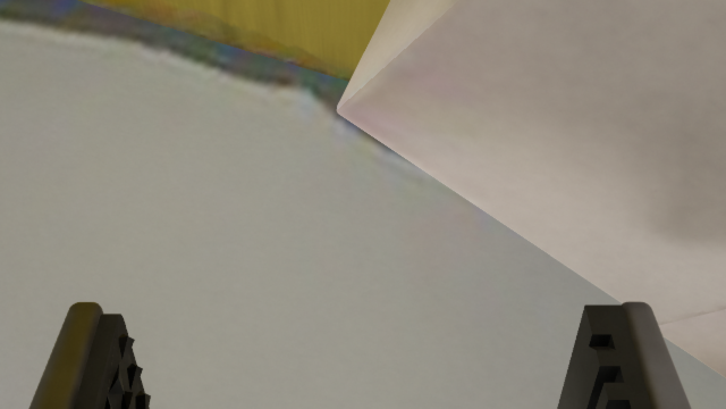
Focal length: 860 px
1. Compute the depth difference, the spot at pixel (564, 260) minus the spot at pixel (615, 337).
4.9 centimeters.
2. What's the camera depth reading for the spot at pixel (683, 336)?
14.3 centimeters.
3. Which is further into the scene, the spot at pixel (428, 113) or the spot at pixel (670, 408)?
The spot at pixel (428, 113).
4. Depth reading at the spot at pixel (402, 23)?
12.0 centimeters.
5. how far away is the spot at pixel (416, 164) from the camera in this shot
13.1 centimeters.
